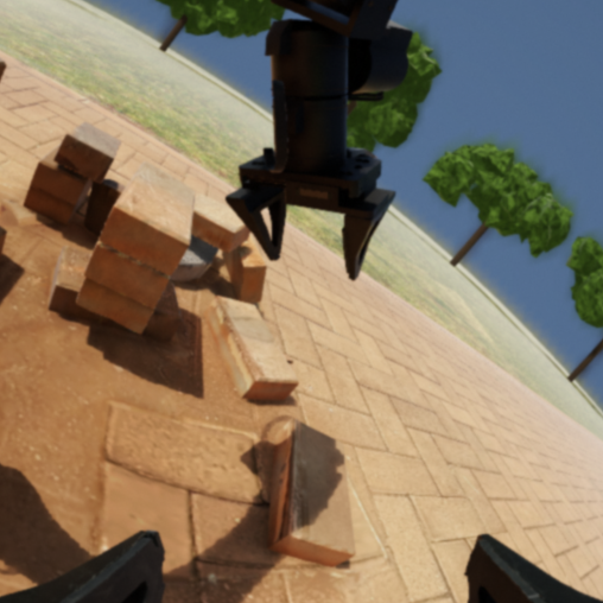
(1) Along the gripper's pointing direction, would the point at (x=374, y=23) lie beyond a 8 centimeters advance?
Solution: yes
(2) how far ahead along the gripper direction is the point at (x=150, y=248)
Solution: Only counting the approach direction, the point at (x=150, y=248) is forward of the fingertip plane by 32.5 centimeters.
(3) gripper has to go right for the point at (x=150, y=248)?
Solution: no
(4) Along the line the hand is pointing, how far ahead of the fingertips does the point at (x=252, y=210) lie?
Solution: Only counting the approach direction, the point at (x=252, y=210) is forward of the fingertip plane by 25.4 centimeters.
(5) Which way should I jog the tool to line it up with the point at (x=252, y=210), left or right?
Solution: Relative to the gripper, the point at (x=252, y=210) is on the left.
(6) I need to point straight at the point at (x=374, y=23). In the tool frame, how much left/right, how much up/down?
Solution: The in-plane displacement from the gripper axis to the point at (x=374, y=23) amounts to 3.3 centimeters right and 21.1 centimeters up.
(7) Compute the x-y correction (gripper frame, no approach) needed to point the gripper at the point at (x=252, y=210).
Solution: The alignment correction needed for the point at (x=252, y=210) in gripper coordinates is 6.1 centimeters left and 8.5 centimeters up.
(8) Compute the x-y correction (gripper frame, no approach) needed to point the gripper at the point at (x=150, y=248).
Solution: The in-plane displacement from the gripper axis to the point at (x=150, y=248) amounts to 19.4 centimeters left and 4.9 centimeters up.
